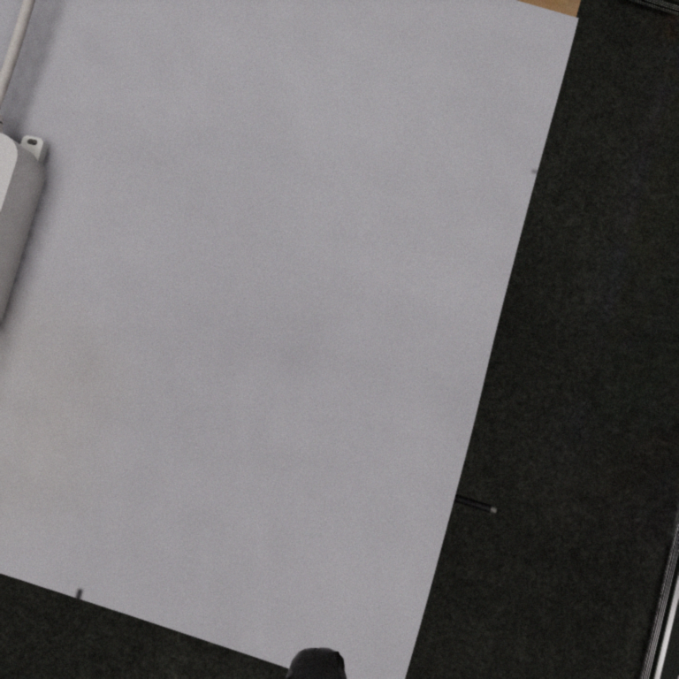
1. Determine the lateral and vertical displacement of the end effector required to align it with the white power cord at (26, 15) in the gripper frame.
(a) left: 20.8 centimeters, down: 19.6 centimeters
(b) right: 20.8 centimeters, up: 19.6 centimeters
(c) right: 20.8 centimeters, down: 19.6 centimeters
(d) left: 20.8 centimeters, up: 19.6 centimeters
(d) left: 20.8 centimeters, up: 19.6 centimeters
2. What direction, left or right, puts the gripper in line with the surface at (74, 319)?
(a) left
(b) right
(a) left
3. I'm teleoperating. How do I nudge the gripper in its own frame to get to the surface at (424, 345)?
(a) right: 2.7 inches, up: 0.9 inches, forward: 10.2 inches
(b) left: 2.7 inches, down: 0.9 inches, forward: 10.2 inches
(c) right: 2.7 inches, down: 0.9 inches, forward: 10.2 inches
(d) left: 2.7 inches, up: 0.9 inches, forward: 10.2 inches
(c) right: 2.7 inches, down: 0.9 inches, forward: 10.2 inches
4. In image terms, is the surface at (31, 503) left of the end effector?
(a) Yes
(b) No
(a) Yes
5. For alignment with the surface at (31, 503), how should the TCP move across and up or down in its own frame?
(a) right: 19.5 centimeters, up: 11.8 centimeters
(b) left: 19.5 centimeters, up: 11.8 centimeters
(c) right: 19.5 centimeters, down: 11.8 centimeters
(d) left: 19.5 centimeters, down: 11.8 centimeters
(d) left: 19.5 centimeters, down: 11.8 centimeters
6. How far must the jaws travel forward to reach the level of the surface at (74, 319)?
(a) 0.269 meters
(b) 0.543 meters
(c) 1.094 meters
(a) 0.269 meters
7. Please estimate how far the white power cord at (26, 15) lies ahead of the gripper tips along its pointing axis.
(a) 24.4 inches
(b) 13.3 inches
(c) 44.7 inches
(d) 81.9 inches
(b) 13.3 inches
